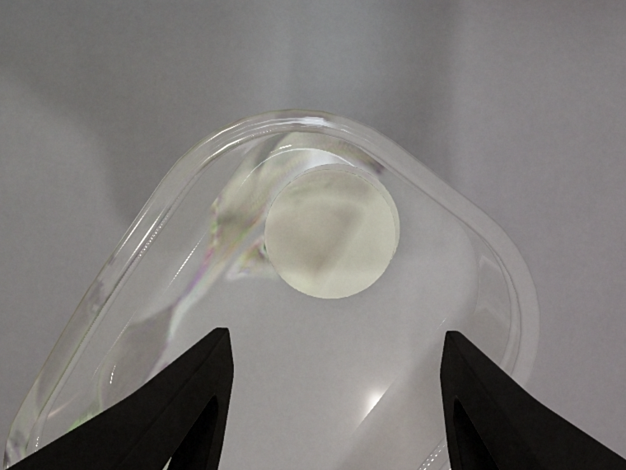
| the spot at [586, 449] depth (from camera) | 2.5 in. |
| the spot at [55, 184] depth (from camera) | 6.5 in. |
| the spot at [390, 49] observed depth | 6.0 in. |
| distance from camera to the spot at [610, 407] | 6.7 in. |
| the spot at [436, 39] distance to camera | 5.9 in. |
